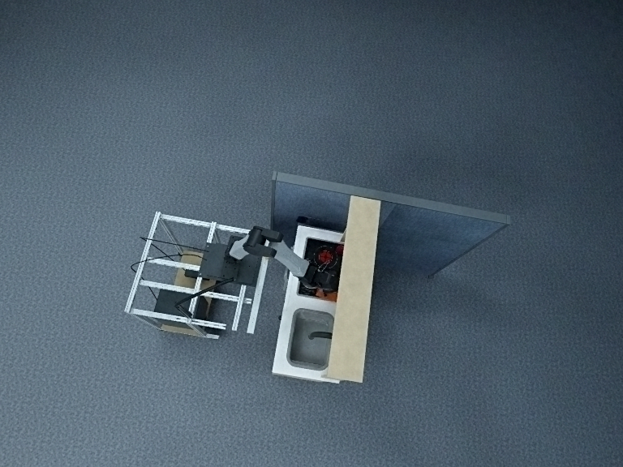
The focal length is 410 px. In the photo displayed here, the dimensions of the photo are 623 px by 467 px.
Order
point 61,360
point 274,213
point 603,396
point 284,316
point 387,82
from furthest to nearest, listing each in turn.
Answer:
1. point 387,82
2. point 603,396
3. point 61,360
4. point 274,213
5. point 284,316

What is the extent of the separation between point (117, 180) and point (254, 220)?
2.961 ft

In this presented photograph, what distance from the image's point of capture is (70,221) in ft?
8.046

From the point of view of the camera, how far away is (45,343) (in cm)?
220.6

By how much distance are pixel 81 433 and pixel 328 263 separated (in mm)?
1547

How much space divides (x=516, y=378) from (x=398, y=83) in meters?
2.176

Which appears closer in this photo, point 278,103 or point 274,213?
point 274,213

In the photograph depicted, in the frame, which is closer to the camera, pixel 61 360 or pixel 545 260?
pixel 61 360

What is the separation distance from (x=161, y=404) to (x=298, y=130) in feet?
6.214

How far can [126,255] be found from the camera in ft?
7.929

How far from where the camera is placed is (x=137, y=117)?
2750mm

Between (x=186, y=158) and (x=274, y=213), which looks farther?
(x=186, y=158)

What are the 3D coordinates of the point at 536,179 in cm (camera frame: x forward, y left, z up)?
(291.2, -160.7, 38.5)

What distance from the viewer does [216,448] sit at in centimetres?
211.6

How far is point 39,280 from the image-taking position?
2.315 meters

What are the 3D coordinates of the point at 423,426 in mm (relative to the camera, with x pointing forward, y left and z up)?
(2260, -622, -1067)

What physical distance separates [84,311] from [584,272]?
3103 millimetres

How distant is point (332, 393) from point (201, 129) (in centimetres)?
188.3

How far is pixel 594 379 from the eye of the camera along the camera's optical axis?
8.045 ft

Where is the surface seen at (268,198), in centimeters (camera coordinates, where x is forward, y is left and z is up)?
(264.2, 28.1, 22.9)

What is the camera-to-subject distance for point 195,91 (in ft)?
9.418

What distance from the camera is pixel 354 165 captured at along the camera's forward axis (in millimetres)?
2794

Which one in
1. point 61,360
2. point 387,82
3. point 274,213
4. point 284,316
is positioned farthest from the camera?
point 387,82
